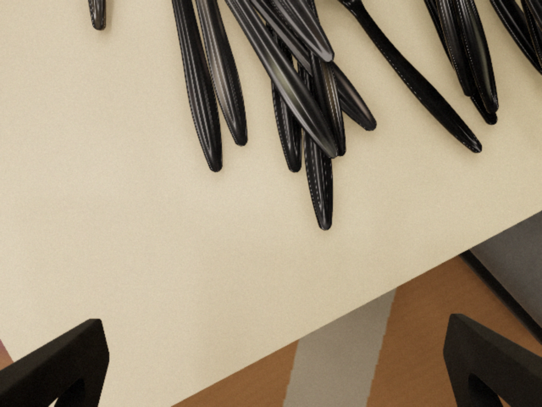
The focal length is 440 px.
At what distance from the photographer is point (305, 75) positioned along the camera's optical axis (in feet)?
0.650

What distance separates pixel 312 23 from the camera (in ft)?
0.604

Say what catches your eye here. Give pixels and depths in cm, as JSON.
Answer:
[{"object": "black utensil", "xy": [288, 132], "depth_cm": 19.9}]

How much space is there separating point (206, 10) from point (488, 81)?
0.418 feet

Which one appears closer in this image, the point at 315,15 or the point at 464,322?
the point at 464,322

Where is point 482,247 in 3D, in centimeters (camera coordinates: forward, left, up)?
(76.0, -36.6, -7.6)

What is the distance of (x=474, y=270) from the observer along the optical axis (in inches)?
33.97

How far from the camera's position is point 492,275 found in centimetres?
83.8

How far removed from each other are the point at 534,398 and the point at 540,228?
783 mm

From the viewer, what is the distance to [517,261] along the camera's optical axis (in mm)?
748

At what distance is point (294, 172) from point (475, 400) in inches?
4.78

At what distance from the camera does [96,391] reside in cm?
10.9

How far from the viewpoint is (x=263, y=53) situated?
0.635 feet

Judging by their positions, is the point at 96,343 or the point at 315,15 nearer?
the point at 96,343

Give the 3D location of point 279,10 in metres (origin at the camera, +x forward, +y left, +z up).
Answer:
(0.186, -0.004, 0.082)

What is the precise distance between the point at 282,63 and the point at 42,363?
15.1 centimetres

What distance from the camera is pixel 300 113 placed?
195 millimetres
